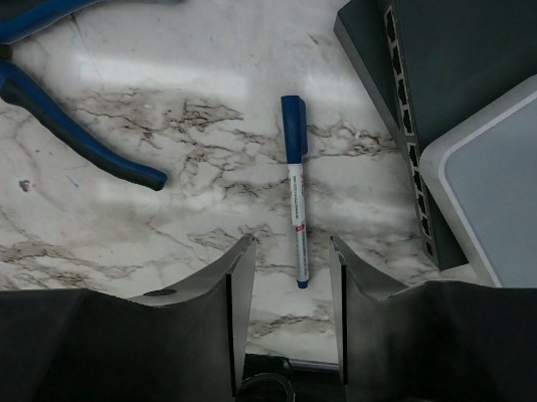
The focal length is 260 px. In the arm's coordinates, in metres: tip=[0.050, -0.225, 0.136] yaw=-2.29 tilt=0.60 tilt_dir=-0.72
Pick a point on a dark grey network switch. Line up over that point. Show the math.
Dark grey network switch: pixel (363, 34)
Spot straight below the gripper: (296, 206)
Error right in the image ≈ 0.039 m
Error up in the image ≈ 0.097 m
Image right, in the arm's axes = (cos(yaw), sin(yaw)) = (cos(-2.29), sin(-2.29)) = (-0.659, -0.752)
Image up, in the arm's axes = (-sin(yaw), cos(yaw)) = (0.752, -0.659)
Move = error right * image right + error up * image up = 0.039 * (-0.659, -0.752) + 0.097 * (0.752, -0.659) = (0.047, -0.093) m
New position = tip + move = (0.050, -0.225) + (0.047, -0.093) = (0.097, -0.318) m
Length of the move = sqrt(0.047^2 + (-0.093)^2) = 0.104 m
Lined up before moving (within 0.02 m)? 0.104 >= 0.02, so no
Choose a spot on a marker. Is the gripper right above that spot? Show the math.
Marker: pixel (300, 228)
Spot straight below the gripper: (296, 206)
Error right in the image ≈ 0.002 m
Error up in the image ≈ -0.018 m
Image right, in the arm's axes = (cos(yaw), sin(yaw)) = (cos(-2.29), sin(-2.29)) = (-0.659, -0.752)
Image up, in the arm's axes = (-sin(yaw), cos(yaw)) = (0.752, -0.659)
Move = error right * image right + error up * image up = 0.002 * (-0.659, -0.752) + (-0.018) * (0.752, -0.659) = (-0.015, 0.010) m
New position = tip + move = (0.050, -0.225) + (-0.015, 0.010) = (0.035, -0.215) m
Length of the move = sqrt((-0.015)^2 + 0.010^2) = 0.018 m
Lined up (within 0.02 m)? 0.018 < 0.02, so yes
